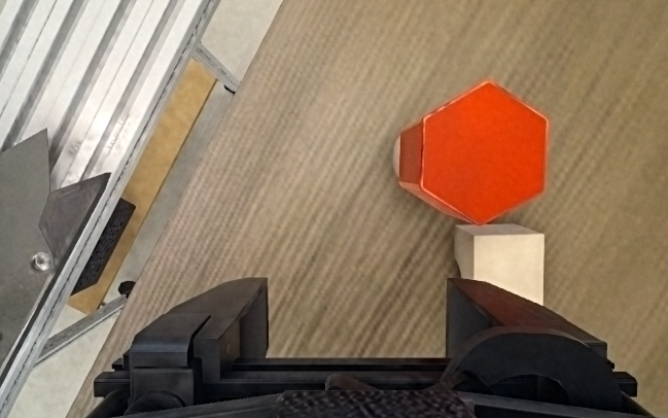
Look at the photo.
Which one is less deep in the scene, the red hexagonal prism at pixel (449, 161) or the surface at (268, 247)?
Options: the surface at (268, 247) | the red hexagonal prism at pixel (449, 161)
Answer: the red hexagonal prism at pixel (449, 161)
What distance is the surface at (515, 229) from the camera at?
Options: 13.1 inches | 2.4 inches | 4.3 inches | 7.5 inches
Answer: 7.5 inches
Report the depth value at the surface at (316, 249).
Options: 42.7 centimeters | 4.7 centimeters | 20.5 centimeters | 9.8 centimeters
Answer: 20.5 centimeters
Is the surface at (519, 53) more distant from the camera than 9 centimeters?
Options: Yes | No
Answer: Yes
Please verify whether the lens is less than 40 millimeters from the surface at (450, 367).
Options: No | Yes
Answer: No
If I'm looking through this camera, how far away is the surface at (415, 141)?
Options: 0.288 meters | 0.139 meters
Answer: 0.139 meters
